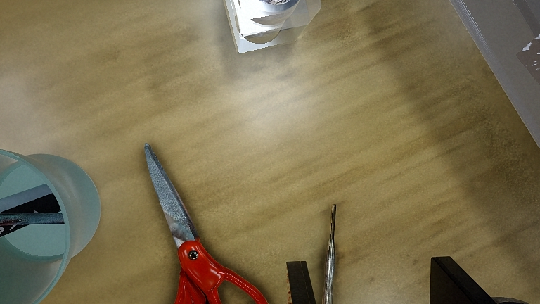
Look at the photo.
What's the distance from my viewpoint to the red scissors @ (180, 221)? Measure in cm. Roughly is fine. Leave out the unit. 27
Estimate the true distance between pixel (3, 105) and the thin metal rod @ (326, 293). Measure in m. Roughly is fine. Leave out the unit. 0.22
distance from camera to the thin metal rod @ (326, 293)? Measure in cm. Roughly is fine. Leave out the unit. 28
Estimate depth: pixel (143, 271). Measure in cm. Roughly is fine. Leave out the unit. 28
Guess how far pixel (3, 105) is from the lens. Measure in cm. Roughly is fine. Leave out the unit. 26
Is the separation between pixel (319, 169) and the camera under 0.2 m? No
